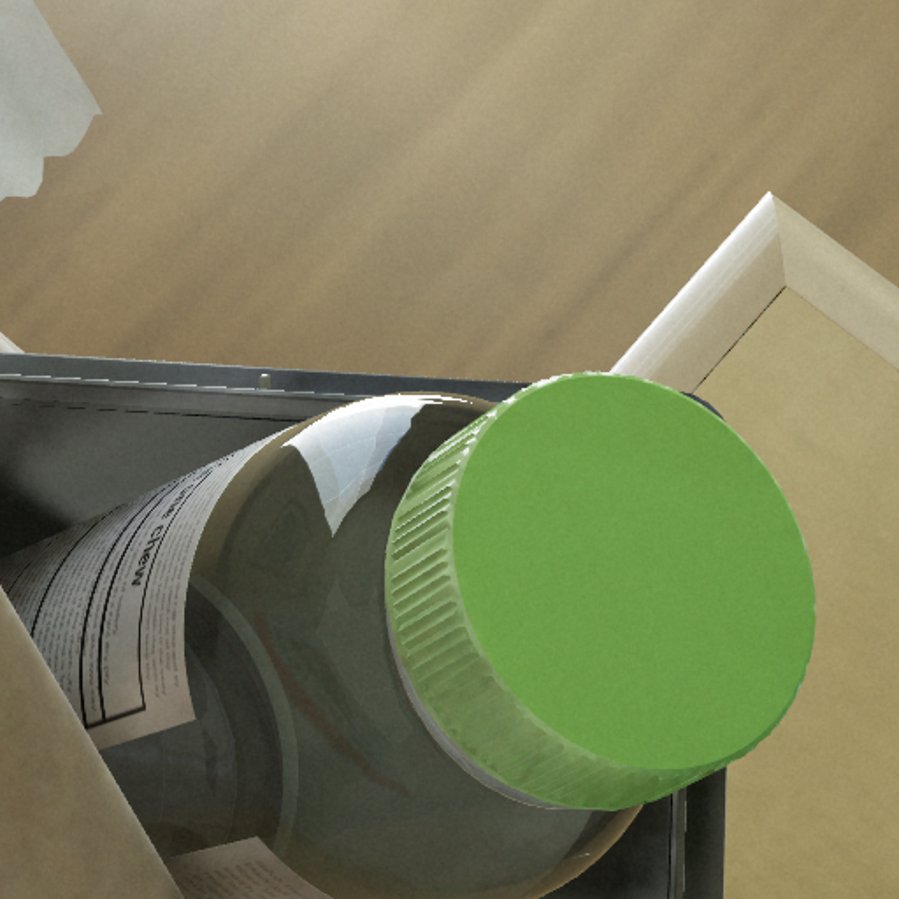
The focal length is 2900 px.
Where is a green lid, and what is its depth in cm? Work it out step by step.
Position in the image: (543, 610)
Opposite edges: (503, 400), (694, 781)
Apparent size = √((694 - 503)² + (781 - 400)²) = 426 px
Actual size ≈ 5.7 cm
Distance from the camera = focal length × actual size / apparent size = 2900 × 5.7 / 426 = 38.8 cm
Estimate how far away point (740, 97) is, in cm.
170.6
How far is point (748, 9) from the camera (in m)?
1.724
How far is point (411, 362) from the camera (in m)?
1.668
